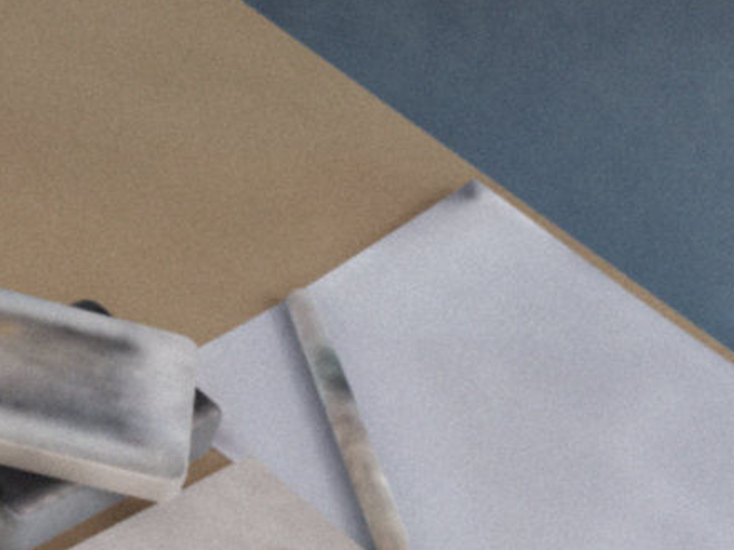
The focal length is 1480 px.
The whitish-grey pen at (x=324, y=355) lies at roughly 0.493 meters from the camera.
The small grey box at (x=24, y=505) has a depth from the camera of 0.384 meters.
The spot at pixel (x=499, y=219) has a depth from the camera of 0.615 meters.
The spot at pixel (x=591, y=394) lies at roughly 0.548 meters from the camera.
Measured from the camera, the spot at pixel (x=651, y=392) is 0.561 meters away.
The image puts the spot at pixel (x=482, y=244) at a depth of 0.599 meters.
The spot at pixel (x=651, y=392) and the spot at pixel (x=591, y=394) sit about 0.027 meters from each other.
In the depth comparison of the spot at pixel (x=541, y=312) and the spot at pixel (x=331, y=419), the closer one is the spot at pixel (x=331, y=419).
